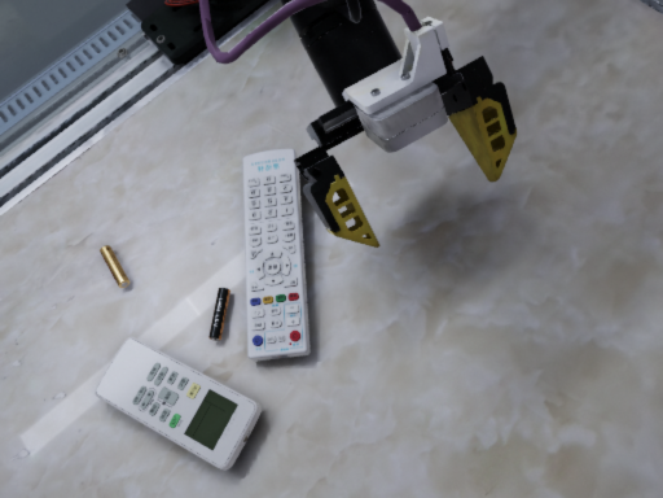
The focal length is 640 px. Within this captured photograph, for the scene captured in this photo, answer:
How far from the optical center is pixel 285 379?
19.86 inches

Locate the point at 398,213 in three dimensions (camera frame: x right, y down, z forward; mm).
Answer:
(56, -30, 545)

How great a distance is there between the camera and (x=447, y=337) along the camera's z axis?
495mm

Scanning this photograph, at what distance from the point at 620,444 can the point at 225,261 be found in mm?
335

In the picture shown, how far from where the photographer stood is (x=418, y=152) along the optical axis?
56.5 cm

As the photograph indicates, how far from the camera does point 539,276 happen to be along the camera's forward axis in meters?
0.501

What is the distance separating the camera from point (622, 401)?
454mm

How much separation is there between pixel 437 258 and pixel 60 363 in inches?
12.93

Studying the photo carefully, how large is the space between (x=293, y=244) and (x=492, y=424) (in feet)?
0.677

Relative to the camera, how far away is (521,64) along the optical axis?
58.3 centimetres

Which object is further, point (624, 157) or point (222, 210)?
point (222, 210)

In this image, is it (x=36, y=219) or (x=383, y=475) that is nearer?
(x=383, y=475)

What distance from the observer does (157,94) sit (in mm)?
648

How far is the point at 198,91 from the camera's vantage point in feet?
2.095

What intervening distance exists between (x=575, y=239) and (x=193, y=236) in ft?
1.055

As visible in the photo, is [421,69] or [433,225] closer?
[421,69]

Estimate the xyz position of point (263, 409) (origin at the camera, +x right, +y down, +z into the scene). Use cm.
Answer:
(-5.3, 12.4, 49.8)
